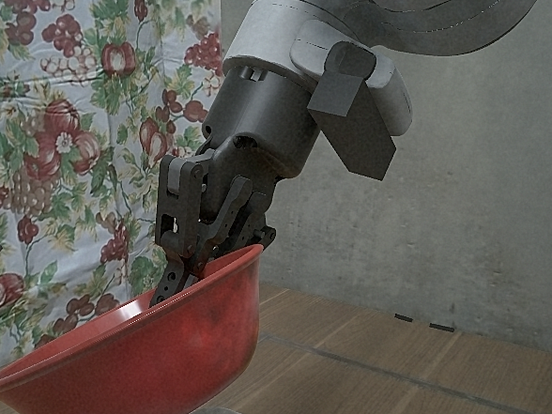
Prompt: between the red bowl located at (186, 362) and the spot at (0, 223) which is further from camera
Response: the spot at (0, 223)

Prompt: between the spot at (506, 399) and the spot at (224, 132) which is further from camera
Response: the spot at (506, 399)

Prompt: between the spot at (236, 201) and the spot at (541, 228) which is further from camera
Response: the spot at (541, 228)

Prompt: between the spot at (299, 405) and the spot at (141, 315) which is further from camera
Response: the spot at (299, 405)

